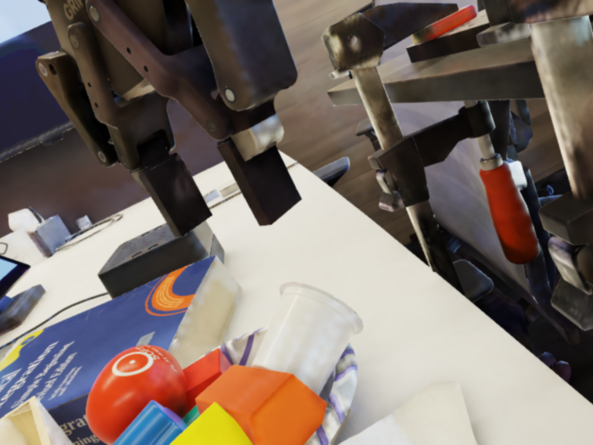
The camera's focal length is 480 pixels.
The z-distance from the camera to the orange-red block at (264, 392) is 21.3cm.
Along the optical axis, the point at (347, 198) is offset behind the point at (23, 378) by 163.4cm.
Compared with the point at (143, 418), the point at (92, 304) is farther from the lens by 50.0cm.
When the point at (333, 59) and the point at (197, 15) are compared by camera distance, the farther is the point at (333, 59).
Between the point at (347, 198) and the orange-red block at (264, 392), the distance is 187.8cm.
Between the point at (92, 304) and the point at (333, 59), the distance is 57.4cm.
Measured from the camera, the point at (212, 45) is 15.5cm away.
The point at (143, 418) lies at a distance from the point at (197, 15) of about 18.4cm.
